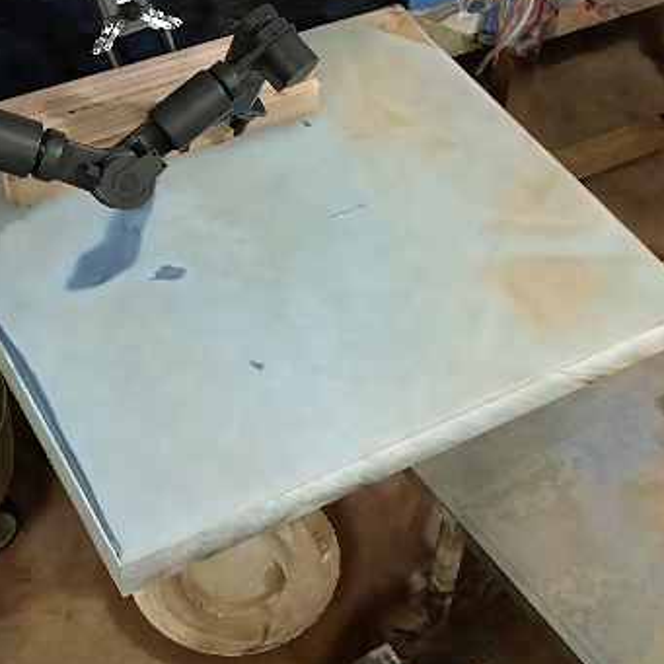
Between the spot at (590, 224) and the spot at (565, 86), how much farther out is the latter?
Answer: 1.77 meters.
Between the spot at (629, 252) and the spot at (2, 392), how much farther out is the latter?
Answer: 0.51 meters.
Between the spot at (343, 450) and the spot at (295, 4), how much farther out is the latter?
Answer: 0.69 meters.
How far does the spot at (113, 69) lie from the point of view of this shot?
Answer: It's about 2.17 meters away.
